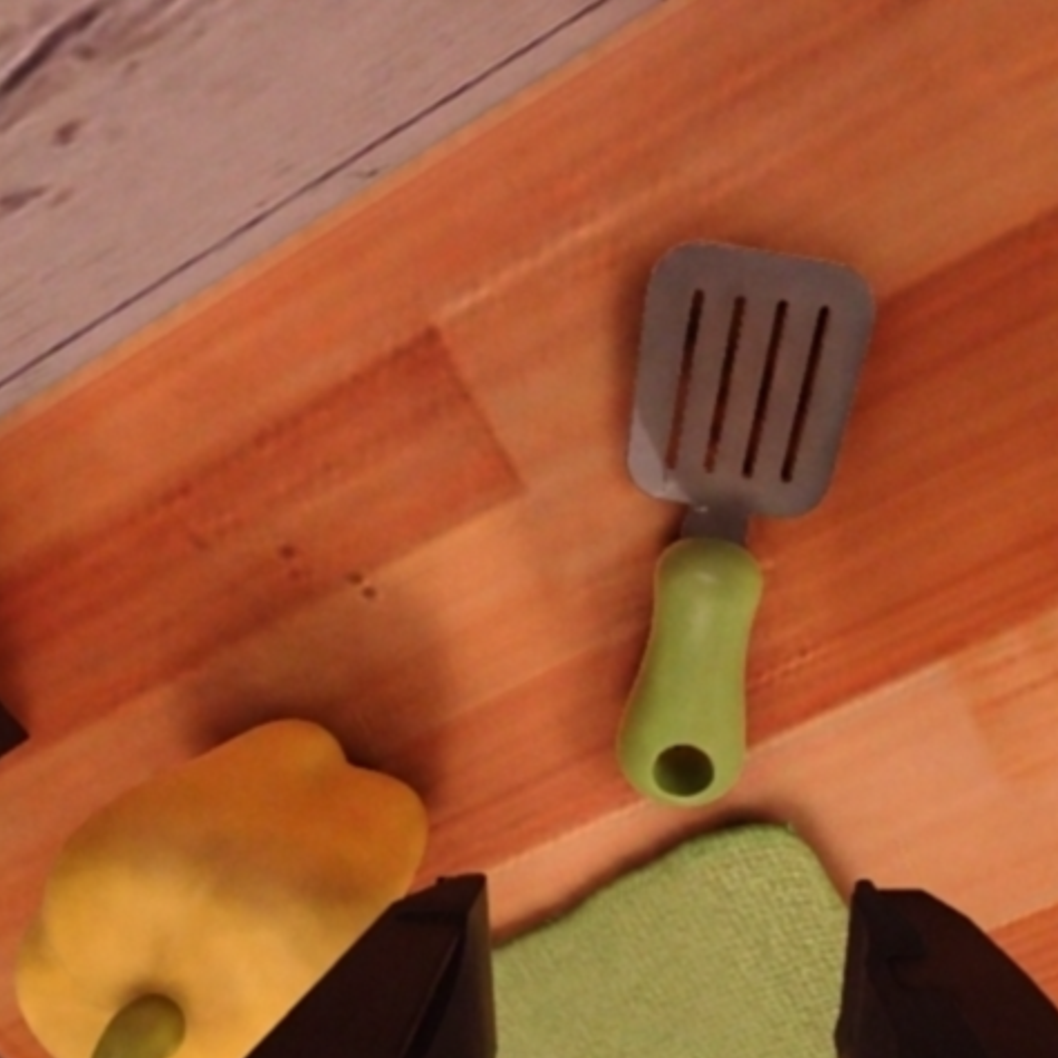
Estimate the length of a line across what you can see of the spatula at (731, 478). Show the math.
Real size ≈ 8.6 cm
Edges: (677, 805), (769, 250)
Size in pixels = √((769 − 677)² + (805 − 250)²) = 563 px
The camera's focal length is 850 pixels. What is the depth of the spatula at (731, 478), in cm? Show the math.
Distance from the camera = focal length × real size ÷ size in pixels = 850 × 8.6 ÷ 563 = 13.0 cm
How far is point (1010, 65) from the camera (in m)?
0.119
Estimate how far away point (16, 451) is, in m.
0.138
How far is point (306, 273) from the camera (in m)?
0.129
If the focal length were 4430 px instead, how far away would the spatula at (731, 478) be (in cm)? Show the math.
Distance from the camera = focal length × real size ÷ size in pixels = 4430 × 8.6 ÷ 563 = 67.7 cm
